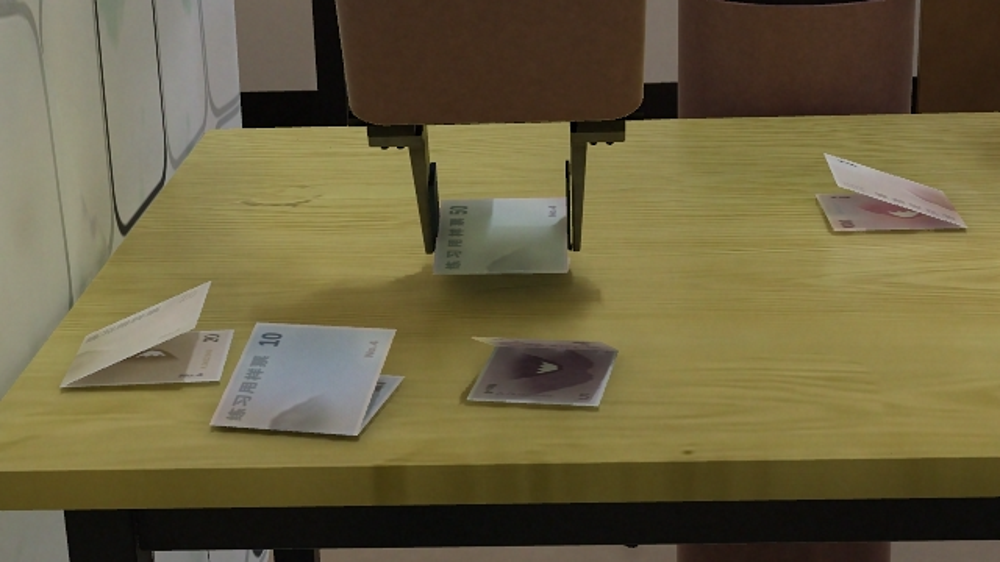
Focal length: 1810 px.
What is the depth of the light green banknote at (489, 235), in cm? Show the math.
Actual size ~ 6.8 cm
Edges: (436, 237), (566, 234)
Size in the image = sqrt((566 - 436)**2 + (237 - 234)**2) = 130 px
Depth = focal length * actual size / size in the image = 1810 * 6.8 / 130 = 94.7 cm
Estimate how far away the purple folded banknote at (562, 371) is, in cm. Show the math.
Actual size ~ 5.8 cm
Edges: (482, 368), (610, 374)
Size in the image = sqrt((610 - 482)**2 + (374 - 368)**2) = 128 px
Depth = focal length * actual size / size in the image = 1810 * 5.8 / 128 = 82.0 cm
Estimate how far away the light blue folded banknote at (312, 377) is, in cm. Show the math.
Actual size ~ 7.3 cm
Edges: (233, 372), (398, 384)
Size in the image = sqrt((398 - 233)**2 + (384 - 372)**2) = 165 px
Depth = focal length * actual size / size in the image = 1810 * 7.3 / 165 = 80.1 cm
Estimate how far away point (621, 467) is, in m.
0.728
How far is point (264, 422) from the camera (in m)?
0.766
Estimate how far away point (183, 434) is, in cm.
76.6
